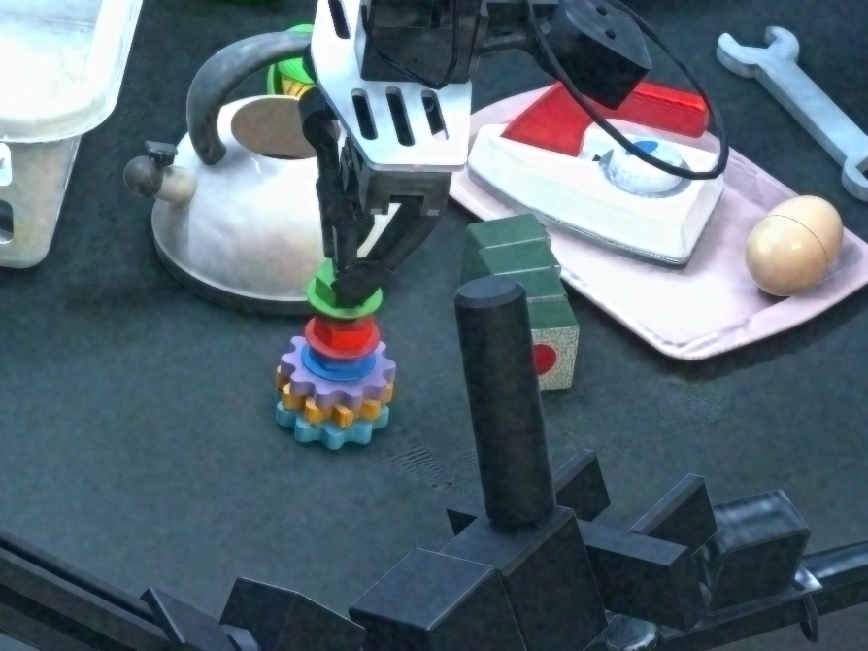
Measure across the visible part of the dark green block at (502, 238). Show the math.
True span ≈ 4.0 cm
Opposite edges: (463, 255), (539, 223)
Span in pixels = √((539 − 463)² + (255 − 223)²) = 82 px
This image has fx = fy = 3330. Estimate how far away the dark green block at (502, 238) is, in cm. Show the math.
Distance from the camera = focal length × true span ÷ span in pixels = 3330 × 4.0 ÷ 82 = 162.4 cm
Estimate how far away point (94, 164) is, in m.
1.695
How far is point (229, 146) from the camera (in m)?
1.597
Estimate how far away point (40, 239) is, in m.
1.599
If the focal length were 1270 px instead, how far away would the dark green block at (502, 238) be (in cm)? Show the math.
Distance from the camera = focal length × true span ÷ span in pixels = 1270 × 4.0 ÷ 82 = 62.0 cm
